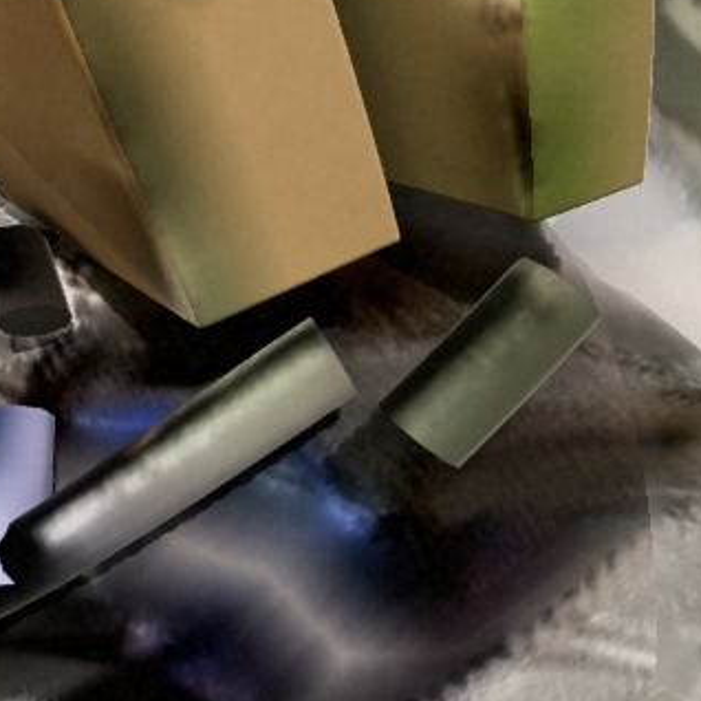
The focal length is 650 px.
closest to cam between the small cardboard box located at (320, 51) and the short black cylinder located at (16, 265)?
the small cardboard box
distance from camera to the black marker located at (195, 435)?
about 3.8 inches
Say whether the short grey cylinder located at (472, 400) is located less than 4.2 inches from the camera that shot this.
yes
